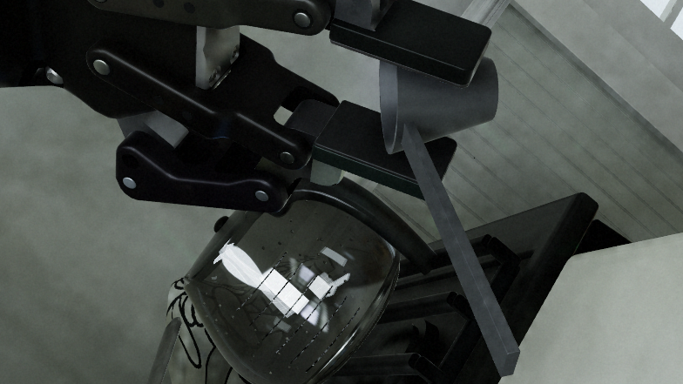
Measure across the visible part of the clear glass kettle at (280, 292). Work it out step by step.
Actual size ≈ 16.8 cm
Opposite edges: (223, 355), (372, 193)
Apparent size = √((372 - 223)² + (355 - 193)²) = 220 px
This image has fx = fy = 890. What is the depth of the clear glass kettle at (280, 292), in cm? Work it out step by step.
Distance = focal length · actual size / apparent size = 890 · 16.8 / 220 = 68.0 cm
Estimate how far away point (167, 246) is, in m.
1.290
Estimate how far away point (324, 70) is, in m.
1.470
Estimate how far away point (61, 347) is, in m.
1.197
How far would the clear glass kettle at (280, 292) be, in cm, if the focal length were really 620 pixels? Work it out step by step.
Distance = focal length · actual size / apparent size = 620 · 16.8 / 220 = 47.3 cm
